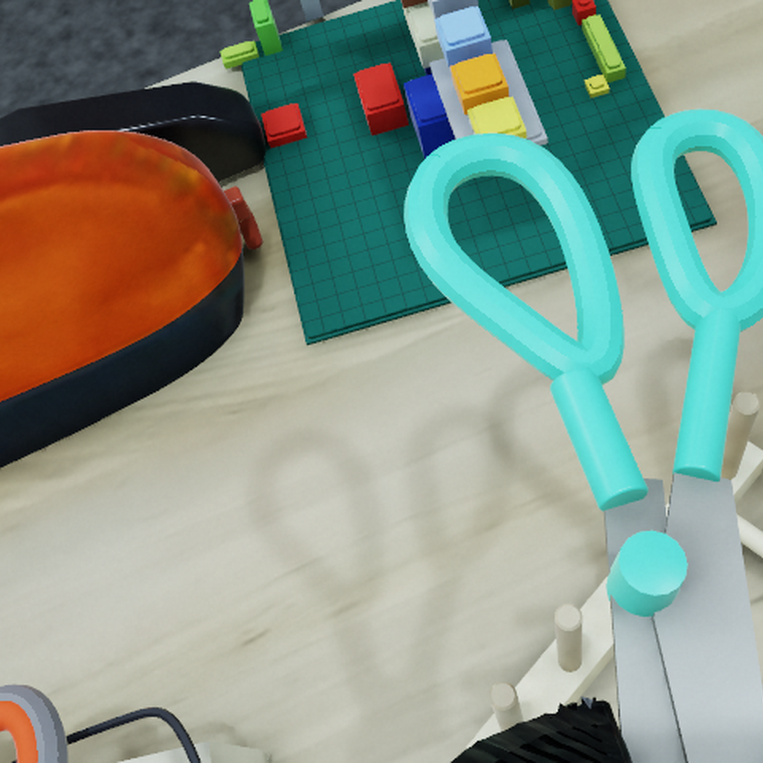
<question>What's the approach-axis offset to the dark coiled cord from the fingertips (inches)?</question>
<answer>approx. 3.2 inches</answer>
<question>What's the approach-axis offset to the grey scissors located at (50, 741) from the fingertips (inches)?</question>
<answer>approx. 2.5 inches</answer>
<question>can u tell if the grey scissors located at (50, 741) is left or right of gripper</question>
<answer>left</answer>
<question>Aligning with the dark coiled cord. Lateral correction? Vertical correction (inches)?</question>
<answer>left 5.3 inches and down 2.9 inches</answer>
